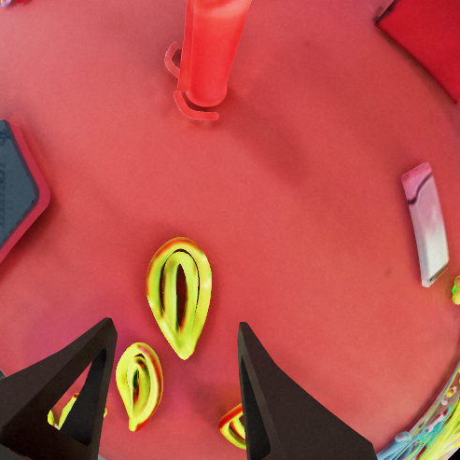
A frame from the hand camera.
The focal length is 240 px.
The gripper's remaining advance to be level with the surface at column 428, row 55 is 3 inches.
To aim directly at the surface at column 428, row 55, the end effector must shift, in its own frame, up.
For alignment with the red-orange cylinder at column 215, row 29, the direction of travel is right.
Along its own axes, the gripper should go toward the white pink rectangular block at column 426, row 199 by 6 inches to the right and 2 inches up.
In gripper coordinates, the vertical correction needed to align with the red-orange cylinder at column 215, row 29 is 5 inches up.
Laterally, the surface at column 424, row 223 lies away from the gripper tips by 6 inches to the right.
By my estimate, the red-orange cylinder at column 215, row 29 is 3 inches from the camera.
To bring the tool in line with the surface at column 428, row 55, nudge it right.
